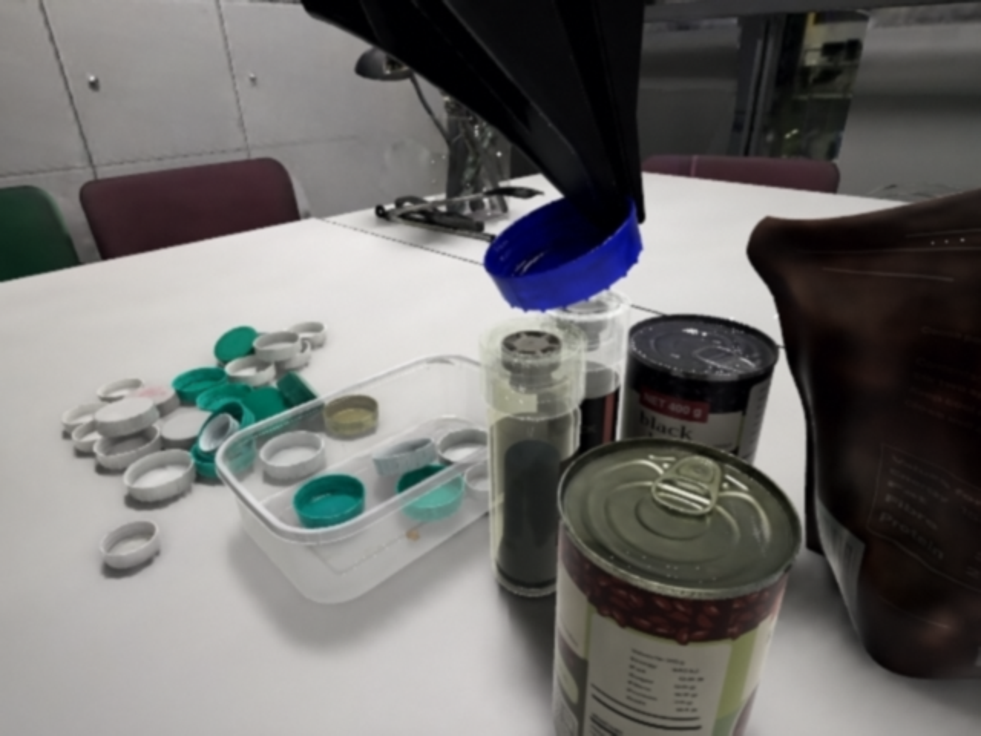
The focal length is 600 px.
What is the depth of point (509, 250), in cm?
17.3
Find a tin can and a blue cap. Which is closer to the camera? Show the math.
Tin can: at (647, 580), depth ≈ 16.6 cm
Blue cap: at (560, 275), depth ≈ 14.2 cm
Depths: 14.2 < 16.6
Answer: blue cap
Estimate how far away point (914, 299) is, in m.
0.23
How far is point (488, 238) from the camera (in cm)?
89.4
